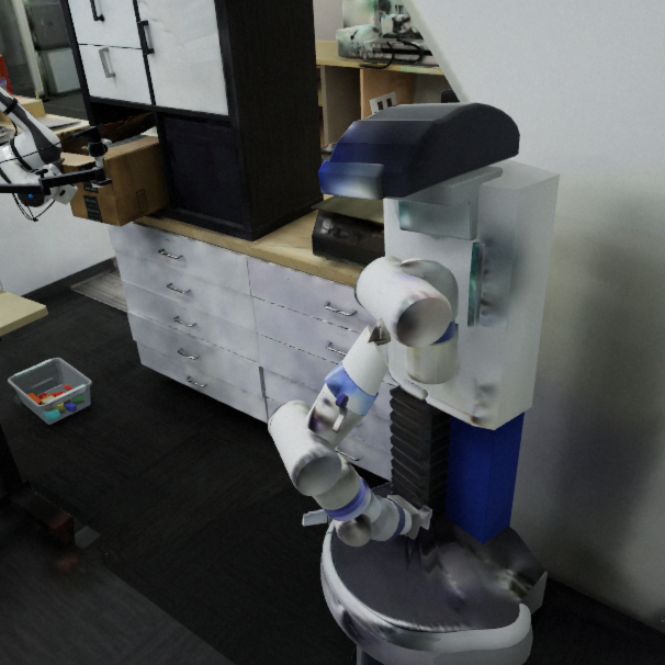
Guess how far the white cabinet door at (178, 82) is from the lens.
approx. 212 cm
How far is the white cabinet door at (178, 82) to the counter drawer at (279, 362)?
approx. 95 cm
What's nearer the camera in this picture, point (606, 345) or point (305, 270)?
point (606, 345)
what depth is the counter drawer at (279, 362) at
approx. 236 cm
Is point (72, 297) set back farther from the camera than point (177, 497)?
yes
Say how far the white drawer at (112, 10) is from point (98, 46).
approx. 16 cm
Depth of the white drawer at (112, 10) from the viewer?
approx. 216 cm
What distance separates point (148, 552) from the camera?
approx. 219 cm
